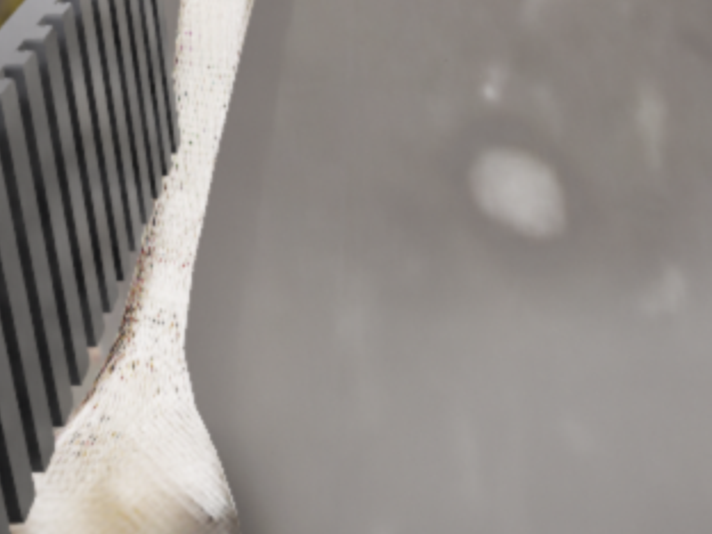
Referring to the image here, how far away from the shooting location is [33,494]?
73mm

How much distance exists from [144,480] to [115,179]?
0.201 feet

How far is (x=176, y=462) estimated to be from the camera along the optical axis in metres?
0.147

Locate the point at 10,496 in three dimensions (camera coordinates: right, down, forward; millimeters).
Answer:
(-17, 11, 70)

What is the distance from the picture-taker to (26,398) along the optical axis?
0.237 ft

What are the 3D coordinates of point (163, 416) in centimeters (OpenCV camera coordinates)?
(-2.0, 1.6, 14.6)

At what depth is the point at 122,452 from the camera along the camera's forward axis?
145 millimetres

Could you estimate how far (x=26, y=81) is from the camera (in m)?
0.073

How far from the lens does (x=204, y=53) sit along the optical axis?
16.1 centimetres

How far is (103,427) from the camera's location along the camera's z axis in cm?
14.4

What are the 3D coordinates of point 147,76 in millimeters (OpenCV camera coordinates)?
(-15, -14, 101)

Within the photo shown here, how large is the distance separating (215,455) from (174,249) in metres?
0.023

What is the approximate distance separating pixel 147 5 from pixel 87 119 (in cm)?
2.0

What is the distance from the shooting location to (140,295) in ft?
0.483

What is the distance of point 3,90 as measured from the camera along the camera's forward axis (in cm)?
6.9
